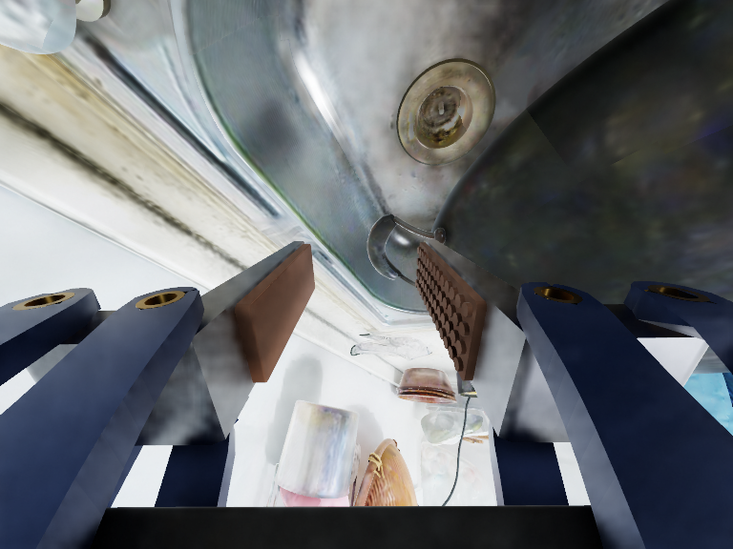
Identify the one closer to the camera: the drain strainer seen at [447, 115] or the brown bowl seen at [436, 399]. The drain strainer
Please report the distance between the lens and the metal utensil holder seen at [324, 466]. About 266 mm
Please report the distance between the lens and the translucent kitchenware seen at [445, 430]. About 704 mm
Tell me the distance from the viewpoint to the surface at [188, 376]. About 36 mm
